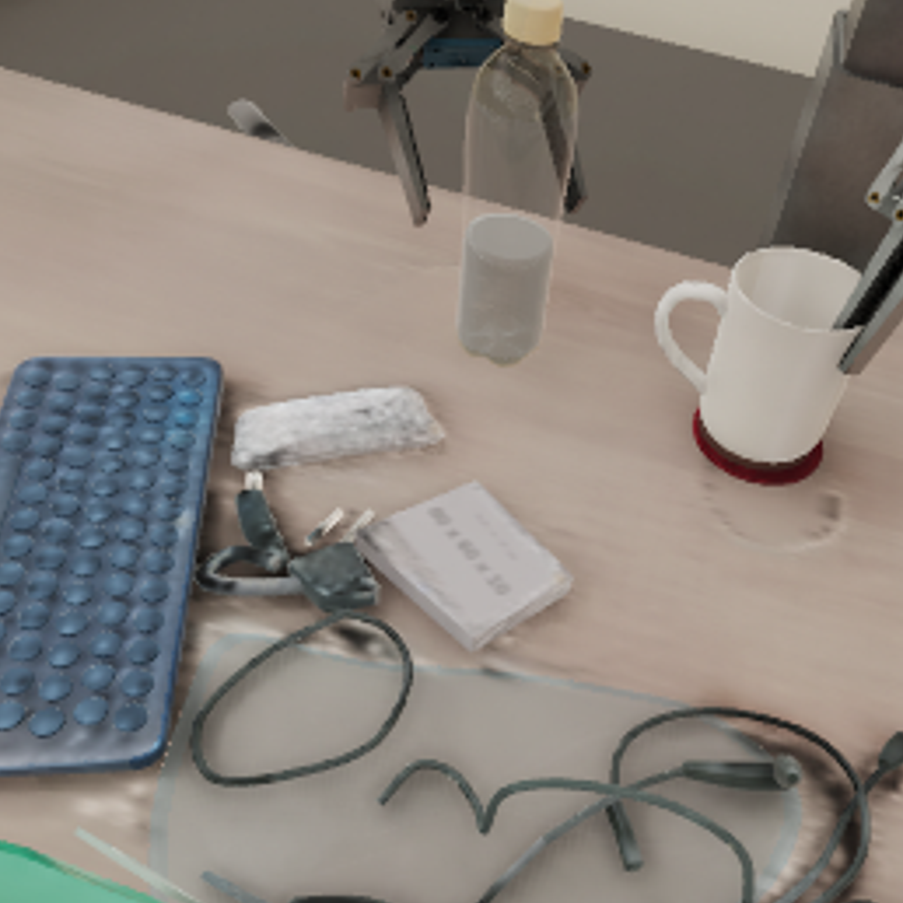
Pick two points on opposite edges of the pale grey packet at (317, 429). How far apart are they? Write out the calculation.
Actual span ≈ 11.6 cm
Edge pixels: (234, 441), (430, 413)
Span in pixels = sqrt((430 - 234)^2 + (441 - 413)^2) = 198 px
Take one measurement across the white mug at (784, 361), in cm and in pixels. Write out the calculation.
Actual span ≈ 11.6 cm
Edge pixels: (738, 262), (819, 437)
Span in pixels = sqrt((819 - 738)^2 + (437 - 262)^2) = 193 px
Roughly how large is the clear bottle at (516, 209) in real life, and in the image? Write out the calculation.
Actual span ≈ 19.6 cm
Edge pixels: (508, 367), (526, 42)
Span in pixels = sqrt((526 - 508)^2 + (367 - 42)^2) = 325 px
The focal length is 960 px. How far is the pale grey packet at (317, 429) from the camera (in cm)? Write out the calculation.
Distance = focal length * actual span / span in pixels = 960 * 11.6 / 198 = 56.2 cm
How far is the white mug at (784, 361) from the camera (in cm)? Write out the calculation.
Distance = focal length * actual span / span in pixels = 960 * 11.6 / 193 = 57.7 cm
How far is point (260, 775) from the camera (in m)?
0.412
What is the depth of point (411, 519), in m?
0.529
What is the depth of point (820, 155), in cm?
76.8
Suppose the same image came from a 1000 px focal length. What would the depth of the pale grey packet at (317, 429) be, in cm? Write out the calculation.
Distance = focal length * actual span / span in pixels = 1000 * 11.6 / 198 = 58.6 cm
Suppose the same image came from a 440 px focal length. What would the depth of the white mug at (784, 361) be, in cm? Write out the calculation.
Distance = focal length * actual span / span in pixels = 440 * 11.6 / 193 = 26.4 cm
